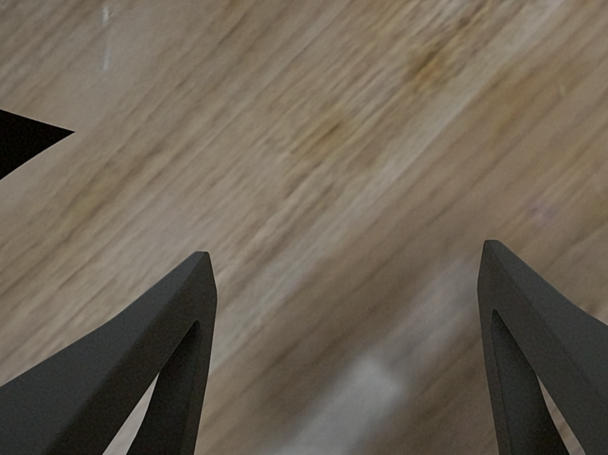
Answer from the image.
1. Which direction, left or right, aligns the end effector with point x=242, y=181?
Left, no doubt.
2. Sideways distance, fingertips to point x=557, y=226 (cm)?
6.9 cm to the right, approximately.
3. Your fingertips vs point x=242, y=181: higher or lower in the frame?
The fingertips are lower in the frame.
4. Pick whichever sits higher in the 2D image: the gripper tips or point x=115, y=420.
The gripper tips are higher in the 2D image.
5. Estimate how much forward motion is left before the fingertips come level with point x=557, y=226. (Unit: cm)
6.3 cm in the pointing direction.
